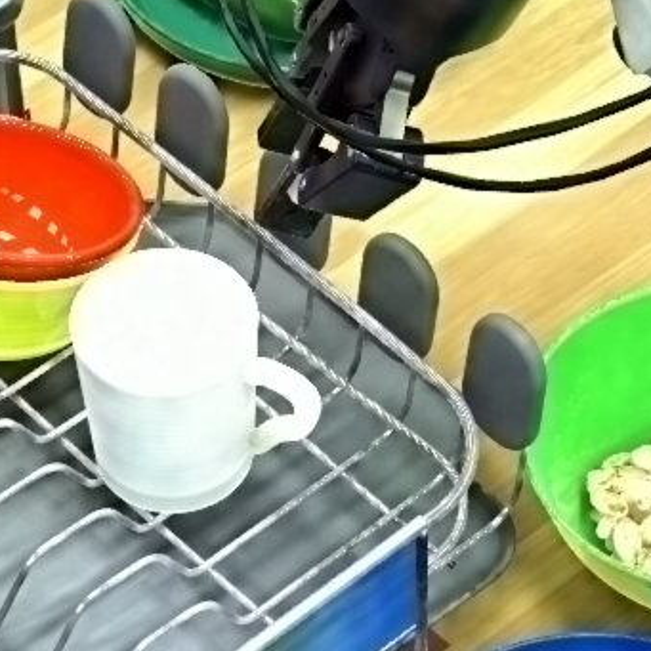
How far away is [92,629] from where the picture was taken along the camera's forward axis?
1.69 metres

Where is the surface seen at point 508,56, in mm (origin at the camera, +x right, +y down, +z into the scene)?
(82, -121, 1930)

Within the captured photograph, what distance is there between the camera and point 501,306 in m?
1.83

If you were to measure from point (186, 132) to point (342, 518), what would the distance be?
0.17 metres

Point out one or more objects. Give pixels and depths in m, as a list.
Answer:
- white mug [167, 335]: 1.708 m

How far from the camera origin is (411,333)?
1689 mm

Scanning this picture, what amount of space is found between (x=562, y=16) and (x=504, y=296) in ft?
0.56

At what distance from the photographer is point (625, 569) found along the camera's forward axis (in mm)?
1654

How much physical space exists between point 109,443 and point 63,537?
4.4cm

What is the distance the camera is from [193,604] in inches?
66.75

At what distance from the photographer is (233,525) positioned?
1.72 metres

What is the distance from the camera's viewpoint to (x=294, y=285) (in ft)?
5.95

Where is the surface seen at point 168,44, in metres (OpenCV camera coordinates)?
(-0.070, -0.125, 1.914)

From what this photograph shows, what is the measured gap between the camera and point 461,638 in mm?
1720
